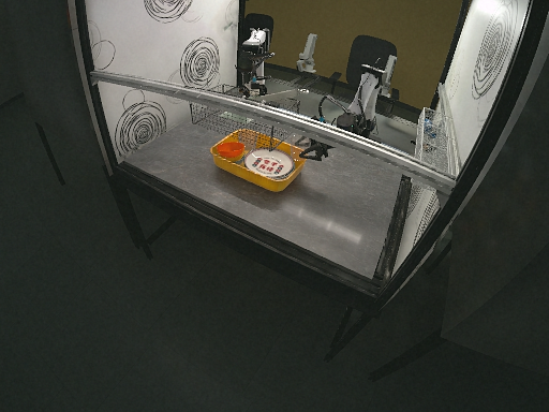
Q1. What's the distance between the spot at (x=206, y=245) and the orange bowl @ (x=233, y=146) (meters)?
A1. 0.85 metres

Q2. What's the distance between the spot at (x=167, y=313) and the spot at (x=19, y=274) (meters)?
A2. 1.24 metres

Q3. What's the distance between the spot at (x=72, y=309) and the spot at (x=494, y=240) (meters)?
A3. 2.04 metres

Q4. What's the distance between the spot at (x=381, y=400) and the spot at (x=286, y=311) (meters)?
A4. 0.73 metres

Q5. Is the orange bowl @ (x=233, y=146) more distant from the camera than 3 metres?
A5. no

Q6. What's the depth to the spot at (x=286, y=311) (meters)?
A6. 1.47 metres

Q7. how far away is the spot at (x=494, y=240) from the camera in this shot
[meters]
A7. 0.63 metres

